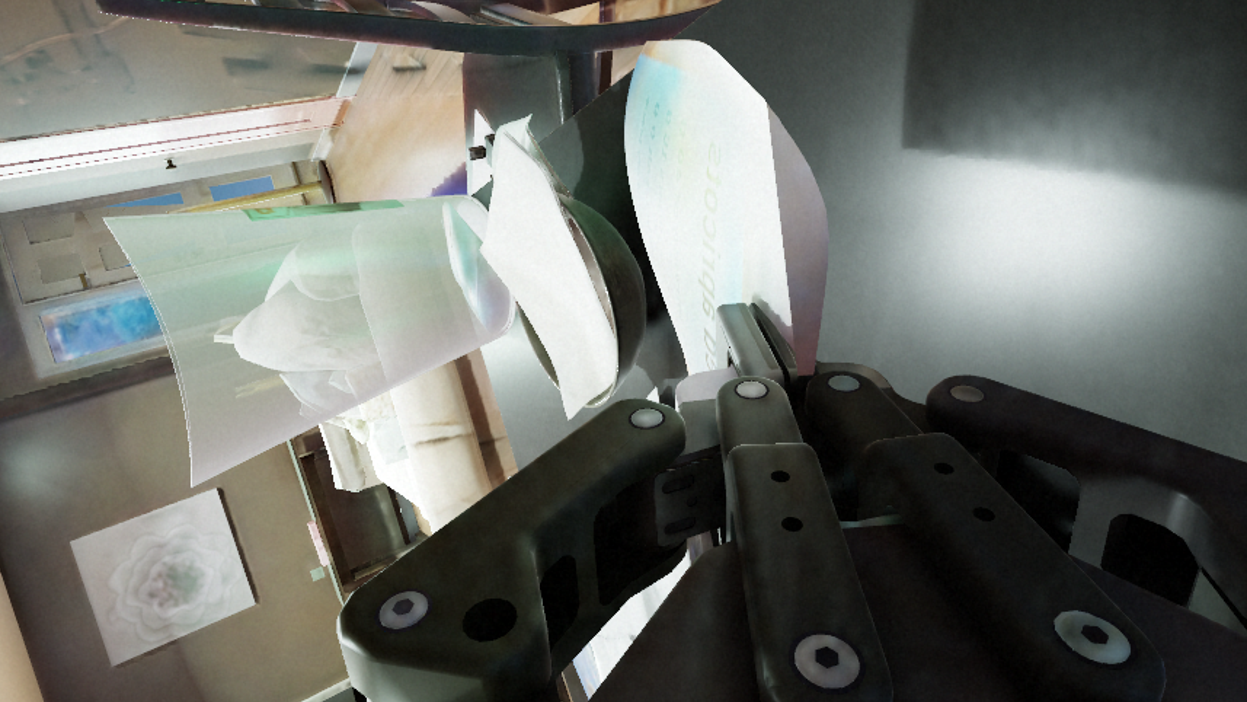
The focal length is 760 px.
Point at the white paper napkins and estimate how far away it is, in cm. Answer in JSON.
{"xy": [515, 252], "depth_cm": 60.7}
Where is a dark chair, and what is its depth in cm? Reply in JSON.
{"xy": [521, 40], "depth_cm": 117.2}
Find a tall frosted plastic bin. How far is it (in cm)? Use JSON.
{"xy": [370, 278], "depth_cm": 70.8}
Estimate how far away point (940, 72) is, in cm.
31.9
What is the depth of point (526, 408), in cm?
87.2
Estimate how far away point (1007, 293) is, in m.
0.321
